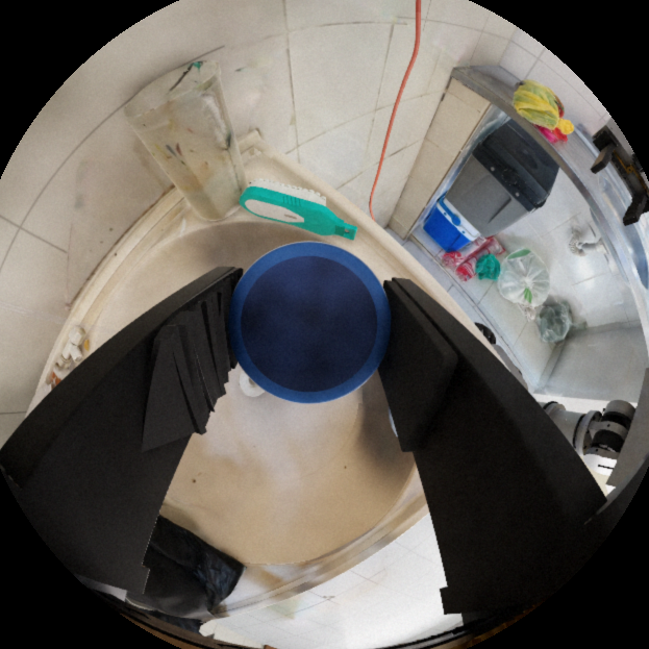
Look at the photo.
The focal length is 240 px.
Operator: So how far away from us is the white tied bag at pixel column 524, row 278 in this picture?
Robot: 990 mm
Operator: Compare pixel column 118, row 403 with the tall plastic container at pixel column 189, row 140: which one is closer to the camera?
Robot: pixel column 118, row 403
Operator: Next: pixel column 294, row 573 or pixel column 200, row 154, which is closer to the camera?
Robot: pixel column 200, row 154
